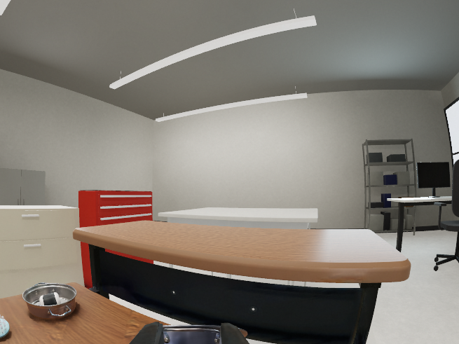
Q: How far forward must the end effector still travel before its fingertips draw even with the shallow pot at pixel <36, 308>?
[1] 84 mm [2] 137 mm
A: 2
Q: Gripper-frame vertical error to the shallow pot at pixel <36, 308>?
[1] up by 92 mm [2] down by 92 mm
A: 2
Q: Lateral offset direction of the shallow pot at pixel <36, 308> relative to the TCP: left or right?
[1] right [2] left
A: 2
